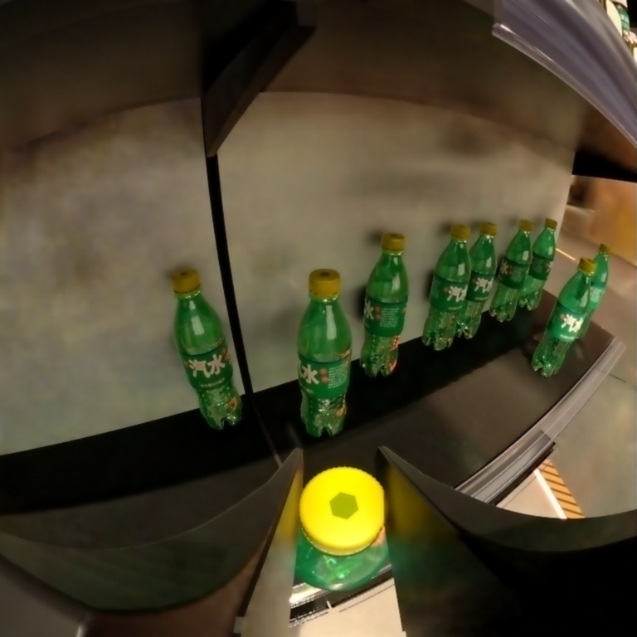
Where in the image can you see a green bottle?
(325,318)

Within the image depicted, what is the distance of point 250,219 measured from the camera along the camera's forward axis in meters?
0.336

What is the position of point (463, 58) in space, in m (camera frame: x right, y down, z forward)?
(0.067, -0.120, 0.100)

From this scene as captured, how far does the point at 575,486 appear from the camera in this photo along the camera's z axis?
32.14 inches

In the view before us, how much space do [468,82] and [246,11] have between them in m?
0.162

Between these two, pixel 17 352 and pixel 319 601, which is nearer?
pixel 17 352

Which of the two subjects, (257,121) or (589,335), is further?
(589,335)

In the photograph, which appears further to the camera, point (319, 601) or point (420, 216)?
point (319, 601)

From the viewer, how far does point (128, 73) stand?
0.102 metres

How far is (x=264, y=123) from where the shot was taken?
28.4 centimetres

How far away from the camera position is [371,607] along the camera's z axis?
60.7 cm

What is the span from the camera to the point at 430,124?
1.184ft

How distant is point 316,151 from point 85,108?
24.5cm

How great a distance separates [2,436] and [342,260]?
615mm

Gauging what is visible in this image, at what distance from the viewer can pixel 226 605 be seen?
24 millimetres

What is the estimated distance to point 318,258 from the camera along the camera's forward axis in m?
0.403

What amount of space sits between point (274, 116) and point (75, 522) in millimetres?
548

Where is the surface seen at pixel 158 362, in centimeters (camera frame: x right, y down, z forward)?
(-21.2, 5.9, 38.0)
